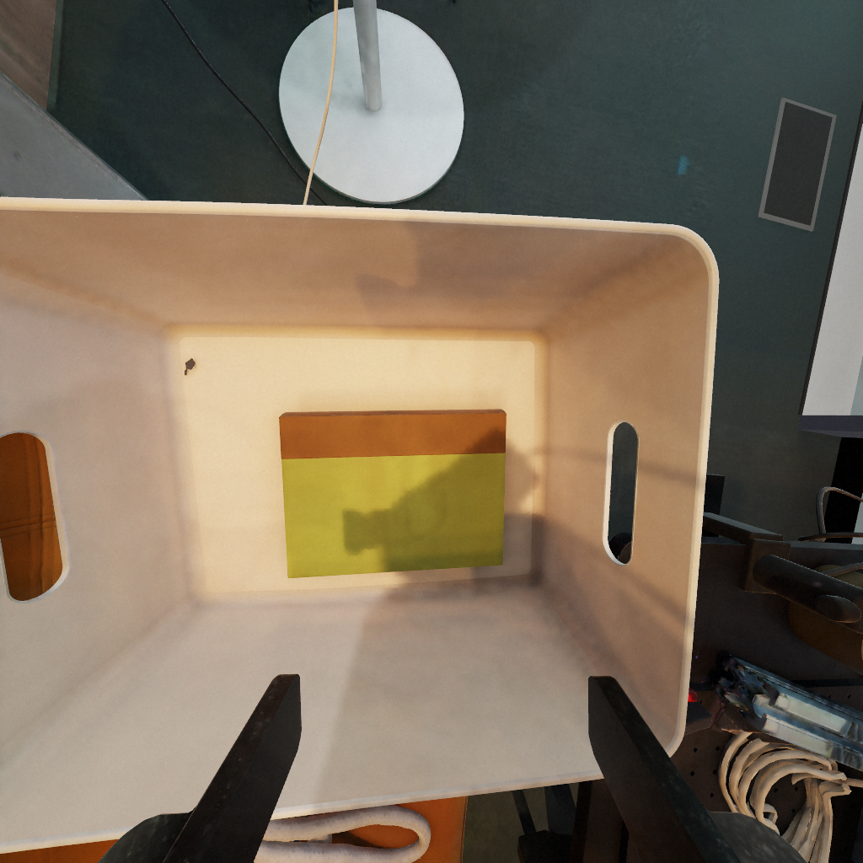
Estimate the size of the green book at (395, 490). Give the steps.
Real size ≈ 19.6 cm
Opposite edges: (283, 495), (504, 487)
Size in the image = sqrt((504 - 283)^2 + (495 - 487)^2) = 221 px
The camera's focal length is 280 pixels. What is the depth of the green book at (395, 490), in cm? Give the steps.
Distance = focal length * real size / size in the image = 280 * 19.6 / 221 = 24.8 cm
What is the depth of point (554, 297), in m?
0.205
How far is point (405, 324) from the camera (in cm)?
26.0
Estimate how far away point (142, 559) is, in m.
0.230
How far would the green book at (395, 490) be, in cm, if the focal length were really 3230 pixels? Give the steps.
Distance = focal length * real size / size in the image = 3230 * 19.6 / 221 = 286.5 cm
